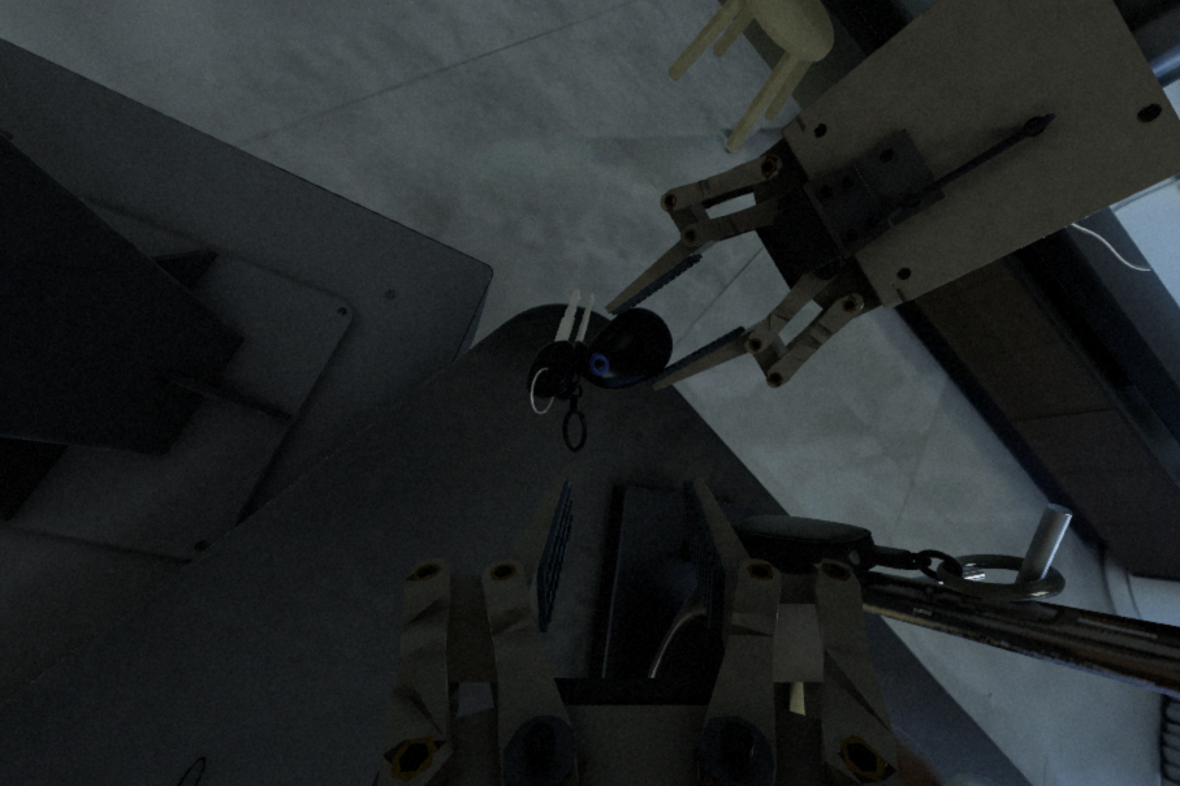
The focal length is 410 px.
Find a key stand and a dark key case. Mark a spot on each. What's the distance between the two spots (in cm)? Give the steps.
Key stand: pixel (1090, 639), depth ≈ 12.2 cm
Dark key case: pixel (800, 544), depth ≈ 20.4 cm
Gap in the image plane ≈ 5.1 cm
Depth gap = 20.4 - 12.2 = 8.2 cm
Straight-line distance = √(gap in the image plane² + depth gap²) = √(5.1² + 8.2²) = 9.7 cm
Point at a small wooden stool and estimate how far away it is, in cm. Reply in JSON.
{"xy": [800, 11], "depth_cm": 105.7}
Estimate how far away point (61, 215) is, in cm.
19.9
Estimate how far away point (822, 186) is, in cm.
13.2
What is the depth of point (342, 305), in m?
0.429
